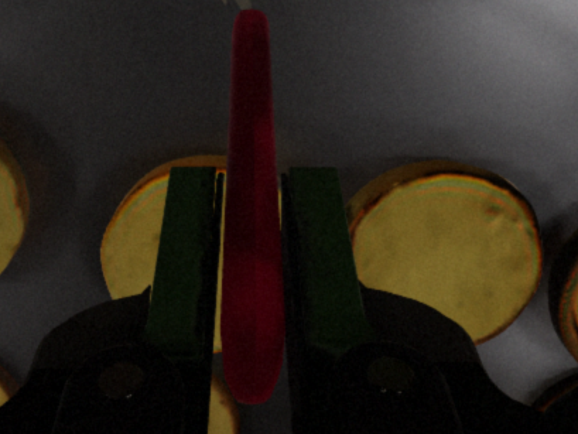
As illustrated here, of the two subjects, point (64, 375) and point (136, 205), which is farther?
point (136, 205)

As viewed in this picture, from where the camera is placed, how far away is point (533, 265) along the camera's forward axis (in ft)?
1.026

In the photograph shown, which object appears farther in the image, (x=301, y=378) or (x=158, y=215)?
(x=158, y=215)

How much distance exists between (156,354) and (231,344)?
0.61 inches

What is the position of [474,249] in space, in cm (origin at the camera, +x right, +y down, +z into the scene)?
(8.2, 1.4, 30.7)

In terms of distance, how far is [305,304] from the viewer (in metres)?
0.078

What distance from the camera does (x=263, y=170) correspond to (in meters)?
0.104

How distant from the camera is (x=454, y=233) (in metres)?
0.303

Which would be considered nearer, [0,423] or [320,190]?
[0,423]

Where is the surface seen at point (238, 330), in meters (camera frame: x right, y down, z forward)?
(-0.006, 0.014, 0.082)

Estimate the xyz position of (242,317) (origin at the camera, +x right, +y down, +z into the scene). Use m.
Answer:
(-0.006, 0.012, 0.083)

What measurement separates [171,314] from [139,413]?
1.5 centimetres

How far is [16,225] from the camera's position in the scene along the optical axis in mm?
287

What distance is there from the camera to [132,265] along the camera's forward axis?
297mm

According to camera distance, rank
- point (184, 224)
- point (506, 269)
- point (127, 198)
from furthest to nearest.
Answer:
point (506, 269), point (127, 198), point (184, 224)

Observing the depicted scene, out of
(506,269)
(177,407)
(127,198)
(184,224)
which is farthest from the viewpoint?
(506,269)

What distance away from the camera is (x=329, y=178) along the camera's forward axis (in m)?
0.101

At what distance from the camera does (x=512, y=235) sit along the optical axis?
306 mm

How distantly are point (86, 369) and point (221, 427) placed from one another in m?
0.311

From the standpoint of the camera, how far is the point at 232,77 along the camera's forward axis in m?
0.128

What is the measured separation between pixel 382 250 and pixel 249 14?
17.6 cm

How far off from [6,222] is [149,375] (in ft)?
0.809
